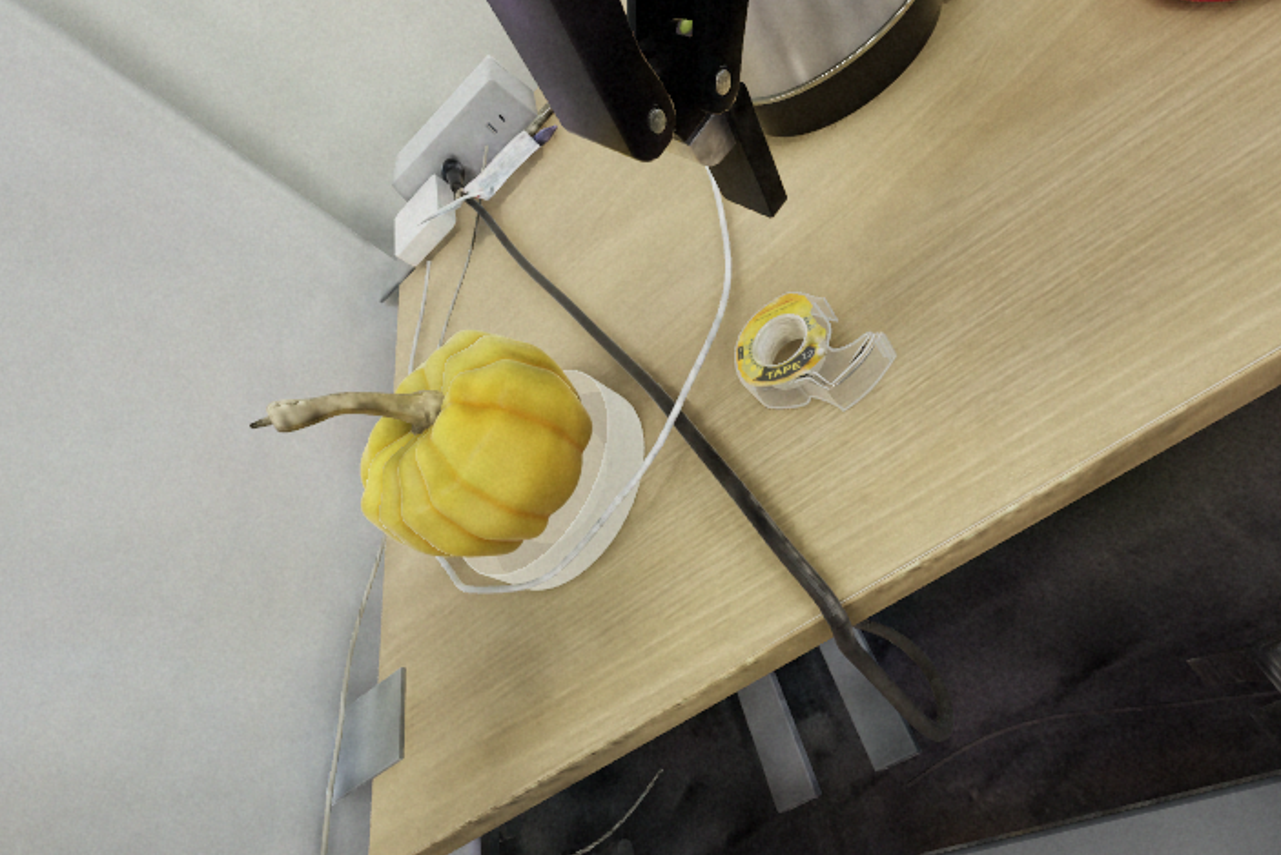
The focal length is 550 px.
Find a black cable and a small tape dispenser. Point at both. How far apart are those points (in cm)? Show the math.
Black cable: pixel (780, 542), depth: about 22.8 cm
Small tape dispenser: pixel (862, 372), depth: about 24.2 cm
Offset across the image: about 8.1 cm
Depth offset = 24.2 - 22.8 = 1.4 cm
Distance = sqrt(offset across the image^2 + depth offset^2) = sqrt(8.1^2 + 1.4^2) = 8.2 cm
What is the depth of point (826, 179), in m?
0.324
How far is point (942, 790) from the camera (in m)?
0.871
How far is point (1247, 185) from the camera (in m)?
0.200
